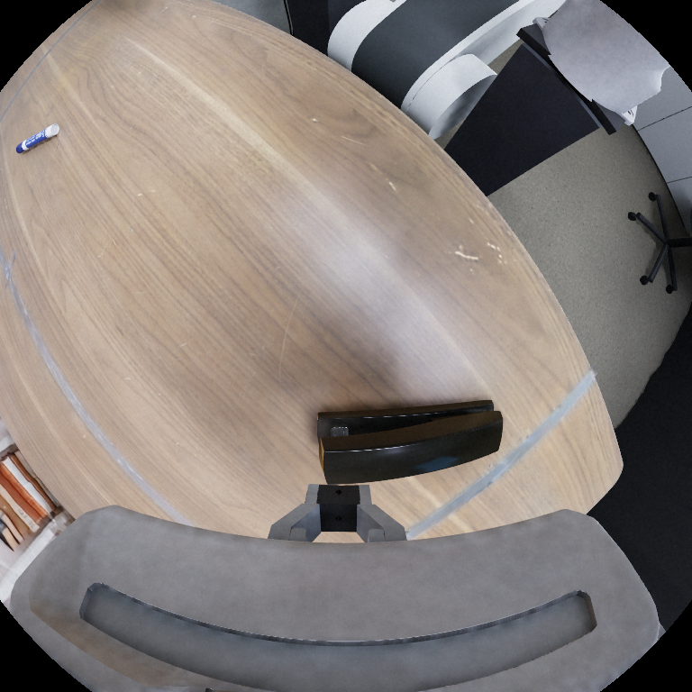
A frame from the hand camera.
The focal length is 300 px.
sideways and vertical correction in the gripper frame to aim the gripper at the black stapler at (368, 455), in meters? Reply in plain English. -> The in-plane displacement from the gripper axis to the black stapler at (368, 455) amounts to 0.019 meters right and 0.010 meters down.
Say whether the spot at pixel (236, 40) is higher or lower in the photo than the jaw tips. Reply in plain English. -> In the photo, the spot at pixel (236, 40) appears higher than the jaw tips.
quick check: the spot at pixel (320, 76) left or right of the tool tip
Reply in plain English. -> From the hand's current position, the spot at pixel (320, 76) is to the left.
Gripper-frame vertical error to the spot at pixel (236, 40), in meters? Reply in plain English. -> The gripper's vertical error to the spot at pixel (236, 40), expressed in its own frame, is 0.385 meters up.
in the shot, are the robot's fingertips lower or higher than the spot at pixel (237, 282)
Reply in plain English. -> The robot's fingertips are lower in the shot.
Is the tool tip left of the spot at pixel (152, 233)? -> no
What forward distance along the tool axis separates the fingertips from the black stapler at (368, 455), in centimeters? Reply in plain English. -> Counting only the direction the gripper points, the black stapler at (368, 455) is ahead of the jaw tips by 5.5 centimeters.
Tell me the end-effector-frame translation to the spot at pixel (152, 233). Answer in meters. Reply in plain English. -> The TCP reaches the spot at pixel (152, 233) after a tool-frame translation of 0.174 meters left, 0.159 meters up and 0.112 meters forward.
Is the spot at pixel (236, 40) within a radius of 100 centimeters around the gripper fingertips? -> yes
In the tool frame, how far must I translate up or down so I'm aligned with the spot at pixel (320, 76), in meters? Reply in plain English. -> The gripper's vertical error to the spot at pixel (320, 76), expressed in its own frame, is 0.307 meters up.
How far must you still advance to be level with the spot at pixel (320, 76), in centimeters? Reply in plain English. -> In the pointing direction, the distance still to close between the jaws and the spot at pixel (320, 76) is 11.1 centimeters.
